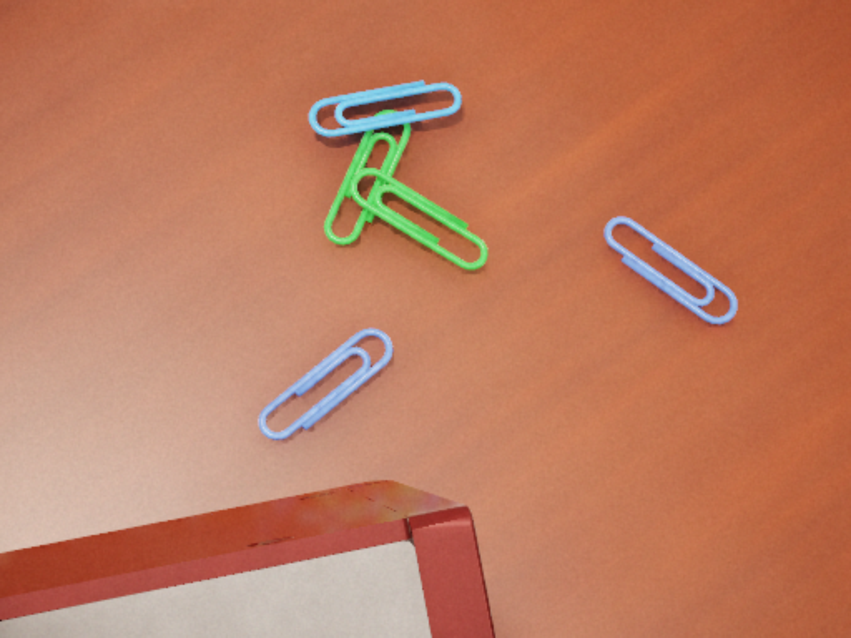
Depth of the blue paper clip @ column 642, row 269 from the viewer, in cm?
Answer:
Depth: 37.9 centimetres.
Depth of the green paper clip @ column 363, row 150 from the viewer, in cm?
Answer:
Depth: 38.3 centimetres.
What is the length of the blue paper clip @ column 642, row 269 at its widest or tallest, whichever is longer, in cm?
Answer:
around 2.8 centimetres
